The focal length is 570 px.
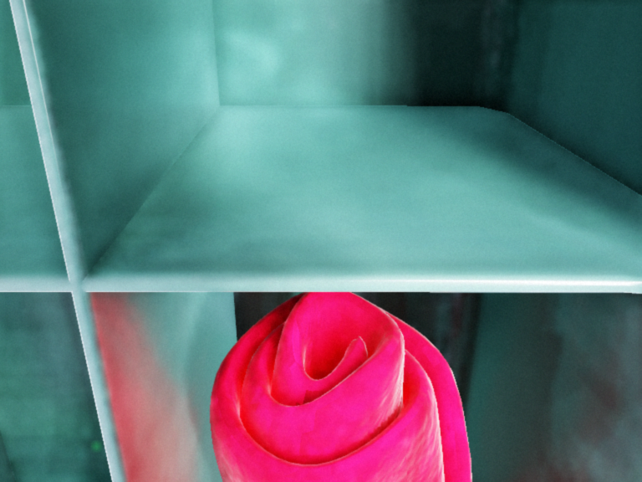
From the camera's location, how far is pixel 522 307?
10.1cm

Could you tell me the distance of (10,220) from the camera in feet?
0.195

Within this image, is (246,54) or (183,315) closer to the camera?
(183,315)

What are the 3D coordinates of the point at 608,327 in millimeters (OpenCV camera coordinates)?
(38, 11, 76)

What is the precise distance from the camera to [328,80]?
4.17 inches

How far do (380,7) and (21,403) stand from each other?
12.0cm

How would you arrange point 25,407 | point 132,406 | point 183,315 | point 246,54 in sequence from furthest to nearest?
1. point 25,407
2. point 246,54
3. point 183,315
4. point 132,406

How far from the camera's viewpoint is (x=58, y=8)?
43 mm

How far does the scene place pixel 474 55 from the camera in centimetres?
10.4

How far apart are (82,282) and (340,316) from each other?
3.3 centimetres

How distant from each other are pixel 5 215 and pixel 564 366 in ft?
0.258

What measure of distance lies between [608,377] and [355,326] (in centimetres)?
3.5

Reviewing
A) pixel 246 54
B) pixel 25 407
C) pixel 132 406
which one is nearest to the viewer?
pixel 132 406

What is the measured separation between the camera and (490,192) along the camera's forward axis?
2.63 inches

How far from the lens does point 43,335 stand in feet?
0.424

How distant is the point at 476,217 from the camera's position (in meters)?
0.060

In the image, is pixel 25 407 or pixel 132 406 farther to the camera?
pixel 25 407

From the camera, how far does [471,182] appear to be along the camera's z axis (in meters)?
0.070

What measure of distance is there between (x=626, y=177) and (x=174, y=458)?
6.8cm

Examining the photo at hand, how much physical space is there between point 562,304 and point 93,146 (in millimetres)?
70

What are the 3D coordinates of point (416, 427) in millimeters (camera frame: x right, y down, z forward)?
(11, 21, 65)

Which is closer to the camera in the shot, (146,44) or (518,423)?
(146,44)

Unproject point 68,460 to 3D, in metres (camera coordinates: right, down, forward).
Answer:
(-0.064, 0.055, 0.145)
